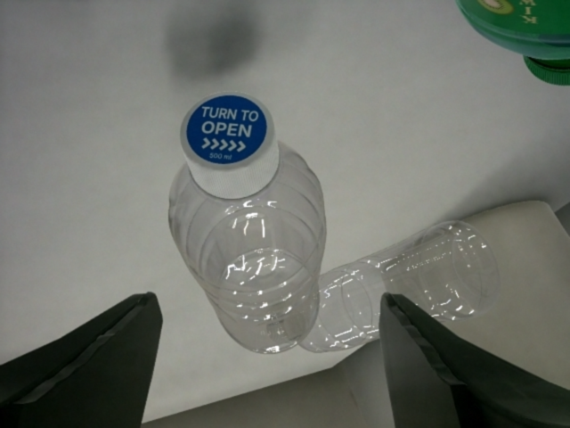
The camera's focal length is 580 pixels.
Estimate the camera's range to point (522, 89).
28.6 cm.
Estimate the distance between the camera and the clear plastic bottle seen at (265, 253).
20.4 cm.
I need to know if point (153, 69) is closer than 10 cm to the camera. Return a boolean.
False
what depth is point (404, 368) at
11.9 cm.
